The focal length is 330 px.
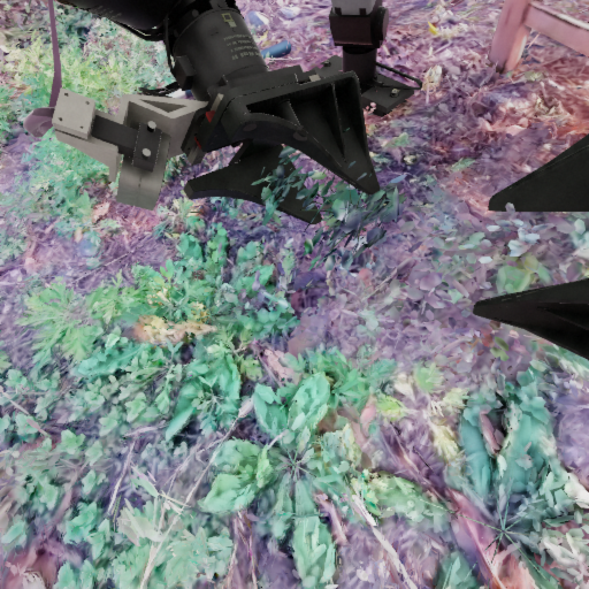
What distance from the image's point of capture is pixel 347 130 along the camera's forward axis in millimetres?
235

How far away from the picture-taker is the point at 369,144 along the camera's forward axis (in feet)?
1.842

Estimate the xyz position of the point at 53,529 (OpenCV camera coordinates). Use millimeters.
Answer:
(-254, 248, 347)

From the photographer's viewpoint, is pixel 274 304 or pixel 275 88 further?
pixel 274 304

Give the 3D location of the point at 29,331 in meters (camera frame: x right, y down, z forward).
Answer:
(-0.377, 0.053, 0.468)

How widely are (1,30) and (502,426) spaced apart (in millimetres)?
1701

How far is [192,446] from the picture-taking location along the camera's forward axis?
0.371 metres

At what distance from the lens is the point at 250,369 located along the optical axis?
0.405m

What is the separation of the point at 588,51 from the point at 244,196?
1.797 ft

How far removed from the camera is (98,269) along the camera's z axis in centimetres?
49.7

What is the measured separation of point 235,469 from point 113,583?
156 millimetres

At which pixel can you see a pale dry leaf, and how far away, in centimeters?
[431, 74], 62.4 centimeters

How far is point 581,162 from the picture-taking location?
0.641 feet

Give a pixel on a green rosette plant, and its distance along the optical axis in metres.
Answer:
(319, 405), 0.329 metres

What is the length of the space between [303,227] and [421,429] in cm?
31.0

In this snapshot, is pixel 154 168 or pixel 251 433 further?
pixel 251 433

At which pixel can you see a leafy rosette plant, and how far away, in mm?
[477,421], 333 mm

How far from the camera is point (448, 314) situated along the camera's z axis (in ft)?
1.288

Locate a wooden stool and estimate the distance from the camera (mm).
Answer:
(509,56), 577 mm

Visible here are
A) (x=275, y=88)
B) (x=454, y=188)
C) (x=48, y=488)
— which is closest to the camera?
(x=275, y=88)

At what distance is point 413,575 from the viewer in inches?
11.21
